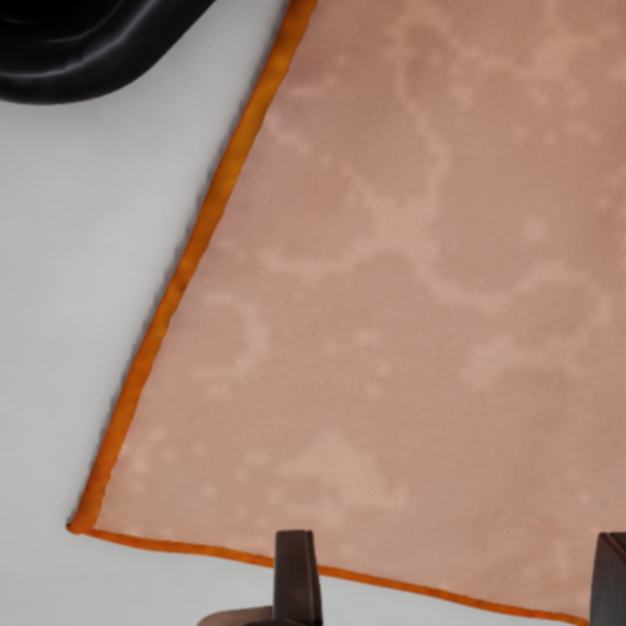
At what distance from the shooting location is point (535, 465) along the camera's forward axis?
32.4cm

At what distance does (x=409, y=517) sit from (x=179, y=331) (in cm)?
12.9

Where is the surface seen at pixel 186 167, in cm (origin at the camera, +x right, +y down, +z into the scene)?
(-3.4, -3.8, 23.5)

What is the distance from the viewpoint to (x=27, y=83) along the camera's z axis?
0.601 ft

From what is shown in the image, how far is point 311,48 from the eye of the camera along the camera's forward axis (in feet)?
0.706

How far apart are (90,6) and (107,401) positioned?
5.50 inches

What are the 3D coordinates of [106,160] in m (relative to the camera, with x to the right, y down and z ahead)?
(-0.054, -0.040, 0.231)

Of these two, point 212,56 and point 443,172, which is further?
point 443,172

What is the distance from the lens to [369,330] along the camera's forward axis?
27.4 cm

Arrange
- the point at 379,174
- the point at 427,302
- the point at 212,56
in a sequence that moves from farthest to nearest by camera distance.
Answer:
the point at 427,302 > the point at 379,174 > the point at 212,56

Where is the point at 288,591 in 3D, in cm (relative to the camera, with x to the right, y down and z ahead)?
(-0.4, 4.3, 13.1)

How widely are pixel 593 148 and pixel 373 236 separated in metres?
0.064

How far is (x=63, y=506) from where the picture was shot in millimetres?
313

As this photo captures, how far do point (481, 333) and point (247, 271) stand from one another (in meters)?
0.080

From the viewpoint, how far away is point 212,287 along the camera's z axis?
255mm

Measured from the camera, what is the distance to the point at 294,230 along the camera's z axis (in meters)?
0.247

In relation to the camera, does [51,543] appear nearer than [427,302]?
No

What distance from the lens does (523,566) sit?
14.33 inches

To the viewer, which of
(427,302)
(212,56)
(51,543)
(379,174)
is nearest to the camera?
(212,56)

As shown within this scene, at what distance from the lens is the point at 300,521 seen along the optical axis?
12.96 inches

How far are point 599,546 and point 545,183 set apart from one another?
122 millimetres

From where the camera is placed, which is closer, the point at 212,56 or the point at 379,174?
the point at 212,56

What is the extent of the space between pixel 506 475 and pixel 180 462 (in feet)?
0.401
